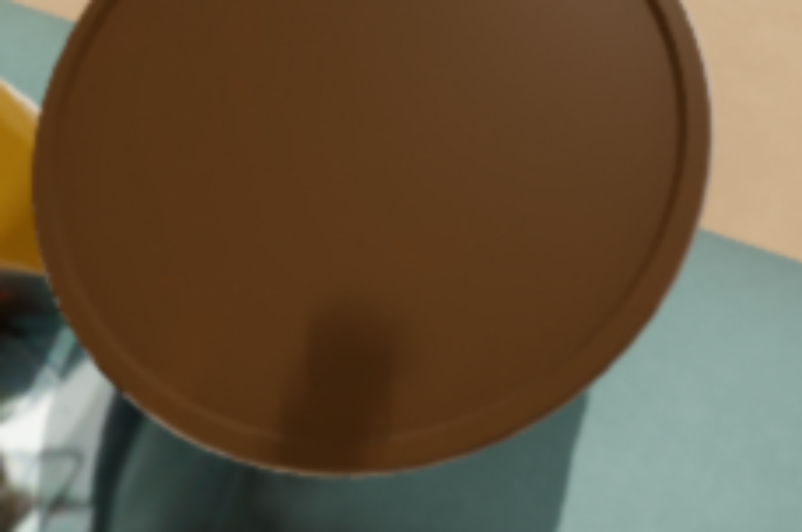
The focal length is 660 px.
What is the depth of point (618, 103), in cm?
10.5
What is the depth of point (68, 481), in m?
0.151
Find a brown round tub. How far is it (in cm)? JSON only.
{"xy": [383, 225], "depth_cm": 10.6}
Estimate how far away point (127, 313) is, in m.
0.109
